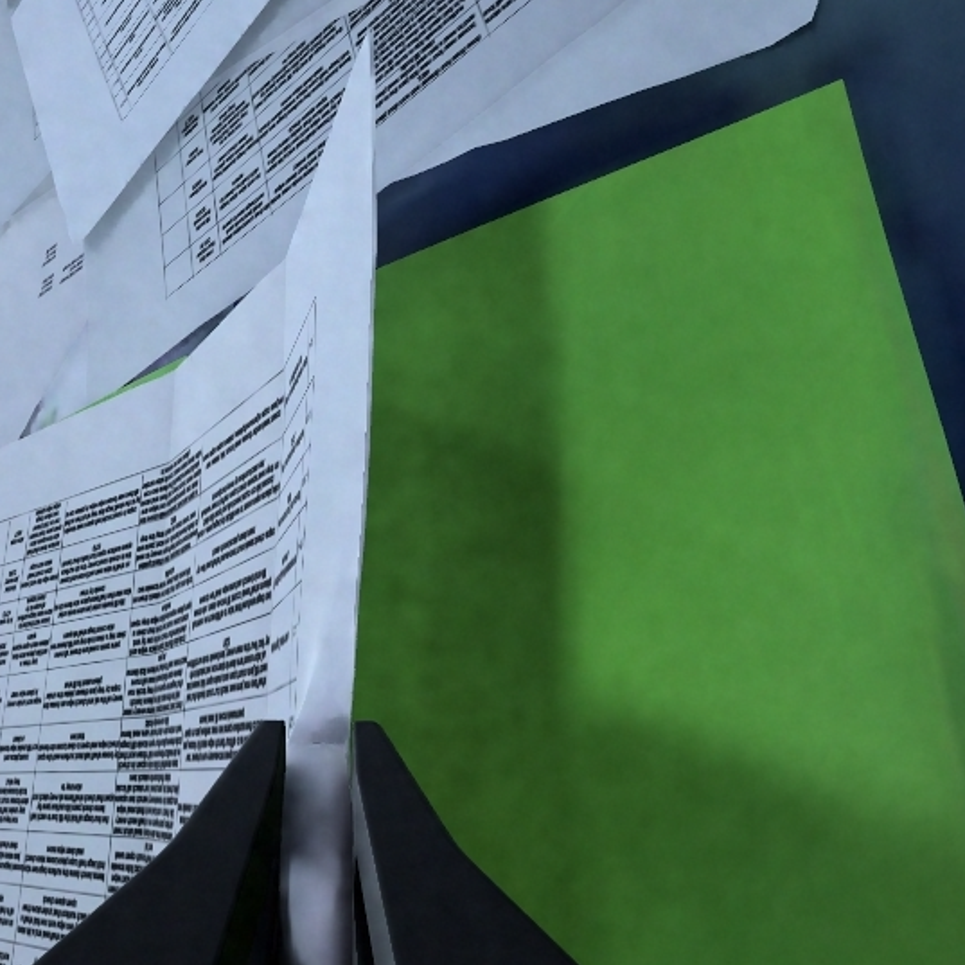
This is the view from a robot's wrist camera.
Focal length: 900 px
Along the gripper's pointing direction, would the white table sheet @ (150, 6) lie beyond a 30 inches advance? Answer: no
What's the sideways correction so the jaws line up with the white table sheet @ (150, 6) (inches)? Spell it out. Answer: left three inches
